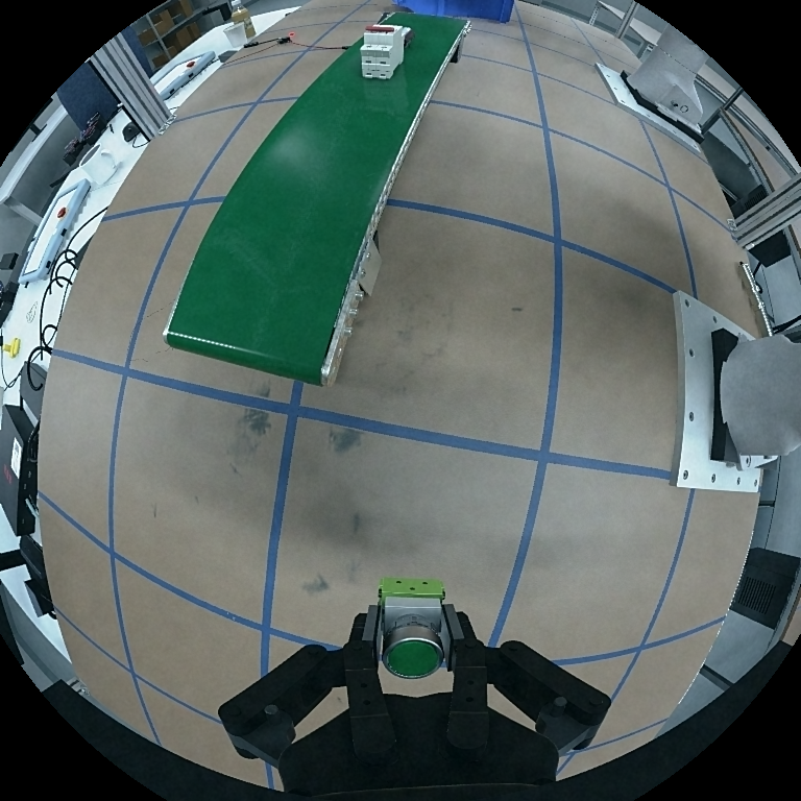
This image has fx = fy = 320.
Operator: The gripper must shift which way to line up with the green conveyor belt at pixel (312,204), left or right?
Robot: left
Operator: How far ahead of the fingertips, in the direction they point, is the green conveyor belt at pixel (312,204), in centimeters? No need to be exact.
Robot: 6
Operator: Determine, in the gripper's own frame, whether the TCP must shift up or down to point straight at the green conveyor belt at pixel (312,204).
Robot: up
